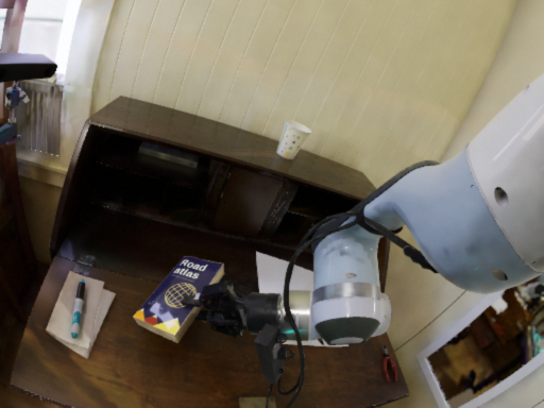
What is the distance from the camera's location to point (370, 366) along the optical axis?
1.997 ft

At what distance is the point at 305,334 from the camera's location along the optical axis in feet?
1.245

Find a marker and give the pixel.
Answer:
(78, 319)

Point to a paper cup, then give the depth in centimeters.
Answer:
[295, 137], 78.7 centimeters

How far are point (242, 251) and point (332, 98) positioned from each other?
2.073 feet

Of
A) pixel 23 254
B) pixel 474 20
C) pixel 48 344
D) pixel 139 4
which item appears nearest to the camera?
pixel 48 344

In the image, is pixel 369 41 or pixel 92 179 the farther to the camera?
pixel 369 41

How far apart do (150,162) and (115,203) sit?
0.551 feet

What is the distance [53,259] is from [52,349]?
0.225 m

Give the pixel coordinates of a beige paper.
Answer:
(96, 312)

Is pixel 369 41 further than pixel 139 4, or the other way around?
pixel 369 41

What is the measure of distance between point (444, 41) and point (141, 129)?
118.6 cm

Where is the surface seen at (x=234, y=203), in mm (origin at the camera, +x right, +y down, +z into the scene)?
(-111, -2, 776)

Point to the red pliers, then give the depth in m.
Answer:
(385, 363), 0.616 m

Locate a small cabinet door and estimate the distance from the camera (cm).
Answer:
(235, 215), 80.2 cm

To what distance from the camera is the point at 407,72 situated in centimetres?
88.0

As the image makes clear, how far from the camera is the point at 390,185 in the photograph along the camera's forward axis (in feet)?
0.830

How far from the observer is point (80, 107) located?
2.438ft

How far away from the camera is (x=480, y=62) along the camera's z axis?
859 millimetres

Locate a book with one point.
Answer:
(182, 278)

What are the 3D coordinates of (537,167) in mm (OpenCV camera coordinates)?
(131, -18, 83)

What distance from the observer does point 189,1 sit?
2.101 feet

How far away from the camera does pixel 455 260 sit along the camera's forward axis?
0.457 feet
